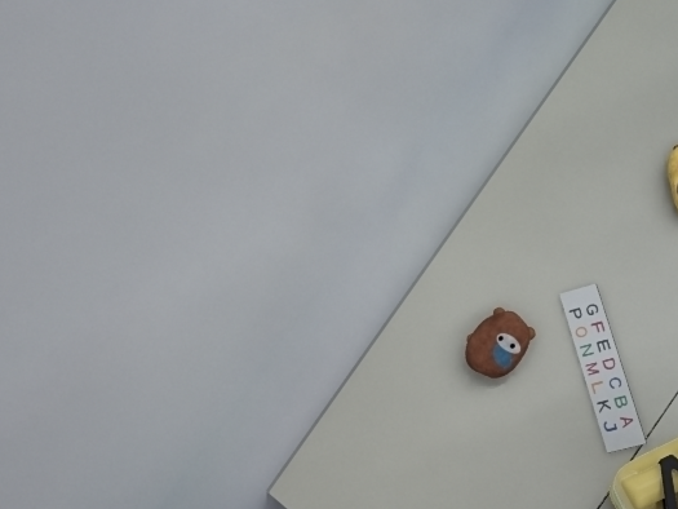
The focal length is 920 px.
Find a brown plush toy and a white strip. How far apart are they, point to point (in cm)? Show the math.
Brown plush toy: at (497, 346), depth ≈ 125.3 cm
White strip: at (593, 333), depth ≈ 126.6 cm
Difference across the image ≈ 13.5 cm
Depth difference = 126.6 − 125.3 = 1.3 cm
Straight-line distance = √(difference across the image² + depth difference²) = √(13.5² + 1.3²) = 13.6 cm
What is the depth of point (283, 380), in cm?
118.4
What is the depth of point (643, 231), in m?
1.29
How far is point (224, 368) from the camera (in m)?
1.04
